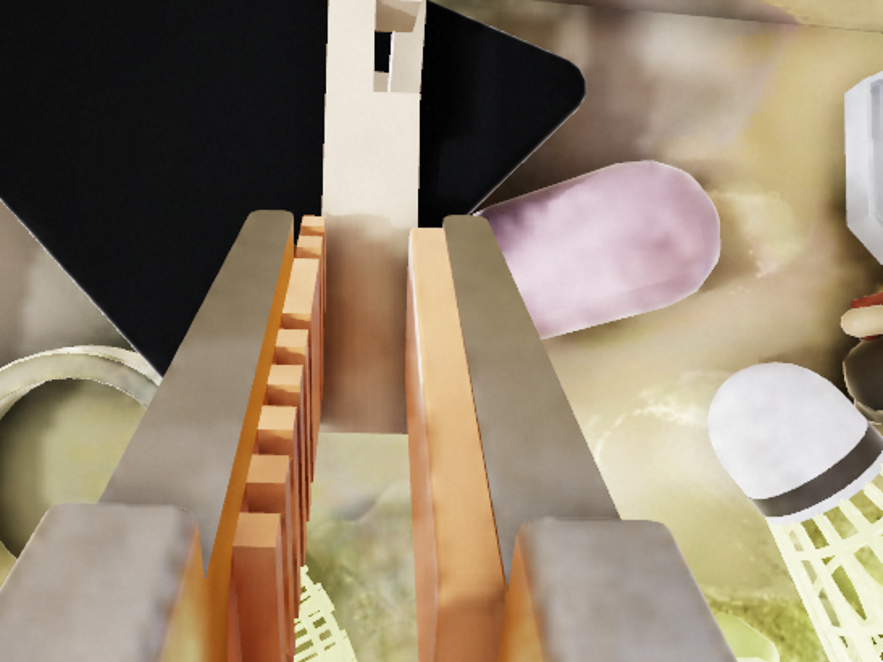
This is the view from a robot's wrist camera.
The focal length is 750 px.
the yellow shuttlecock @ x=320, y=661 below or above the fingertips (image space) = Below.
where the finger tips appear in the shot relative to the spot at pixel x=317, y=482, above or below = Above.
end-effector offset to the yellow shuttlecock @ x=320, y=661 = 0.9 cm to the left / 10.3 cm down / 3.1 cm forward.
